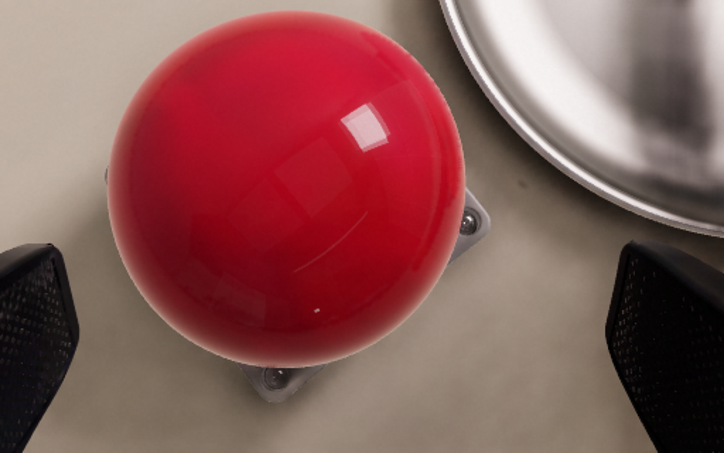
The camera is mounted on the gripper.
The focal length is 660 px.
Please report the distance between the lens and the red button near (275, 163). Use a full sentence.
The red button near (275, 163) appears at a camera distance of 5.3 in.
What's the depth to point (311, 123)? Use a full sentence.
Along the camera's viewing axis, point (311, 123) is 5.3 in out.
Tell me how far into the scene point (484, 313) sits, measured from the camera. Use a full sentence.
Seen from the camera, point (484, 313) lies at a depth of 8.1 in.
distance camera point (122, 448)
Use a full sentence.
Point (122, 448) has a depth from the camera of 7.9 in.
